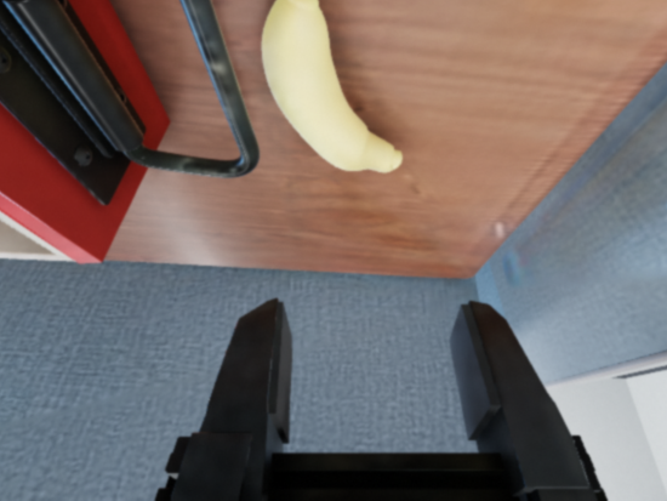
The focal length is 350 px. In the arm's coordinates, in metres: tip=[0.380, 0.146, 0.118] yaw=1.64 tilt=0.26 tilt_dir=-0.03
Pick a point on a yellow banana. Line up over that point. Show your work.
Yellow banana: at (292, 44)
Spot straight below the gripper: (373, 95)
Gap right in the picture ≈ -0.030 m
Gap up in the picture ≈ 0.043 m
Picture right, in the arm's axes = (cos(yaw), sin(yaw)) = (cos(1.64), sin(1.64)) = (-0.069, 0.998)
Picture up, in the arm's axes = (-sin(yaw), cos(yaw)) = (-0.998, -0.069)
Move = gap right × picture right + gap up × picture up = -0.030 × (-0.069, 0.998) + 0.043 × (-0.998, -0.069) = (-0.041, -0.033) m
New position = tip + move = (0.380, 0.146) + (-0.041, -0.033) = (0.339, 0.113) m
Length of the move = √((-0.041)² + (-0.033)²) = 0.053 m
Lined up before moving (within 0.02 m)? 0.053 ≥ 0.02, so no
